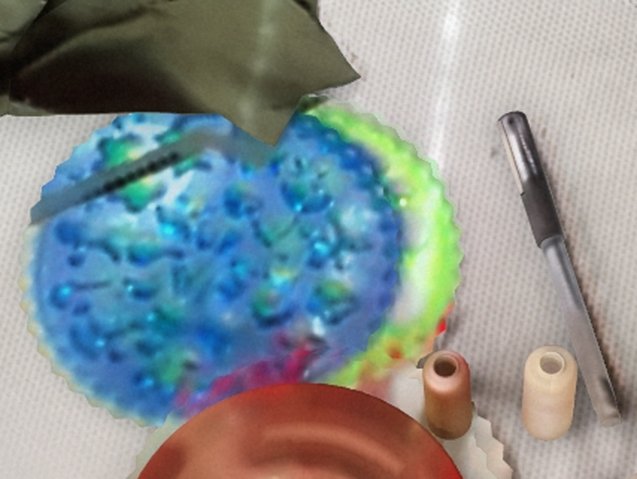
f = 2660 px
**Question:** does the cream thread spool at <542, 367> exceed 50 cm in distance from the camera
**Answer:** Yes

**Question:** Work out how far the pen at <567, 278> is from the camera's viewpoint. Measure in cm.
**Answer:** 111.9

**Question:** distance from pixel <394, 251> to the green scalloped disc at <422, 282> in cm?
**Answer:** 1.9

**Question:** Could you estimate how far the brown thread spool at <454, 415> is from the camera in cm?
**Answer:** 107.3

**Question:** i need the depth for the green scalloped disc at <422, 282>
Measure in cm.
**Answer:** 113.3

**Question:** I want to know how far the olive green fabric scrap at <154, 20> is from the camera. Measure in cm.
**Answer:** 119.0

**Question:** Is pixel <452, 287> nearer than 180 cm to the camera or not?
**Answer:** Yes

